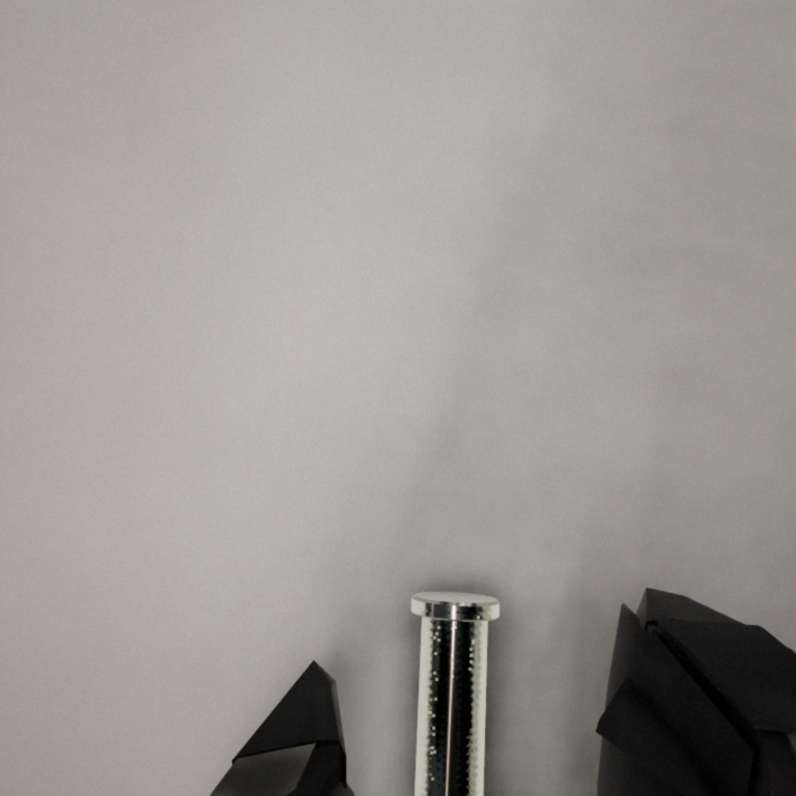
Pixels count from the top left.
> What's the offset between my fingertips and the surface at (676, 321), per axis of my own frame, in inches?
1.9 right, 2.1 up and 2.1 forward
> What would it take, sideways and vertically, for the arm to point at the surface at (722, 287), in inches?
2.3 right and 2.3 up
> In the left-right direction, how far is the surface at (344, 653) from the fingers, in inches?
0.8 left
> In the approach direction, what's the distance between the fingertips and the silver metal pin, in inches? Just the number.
0.5
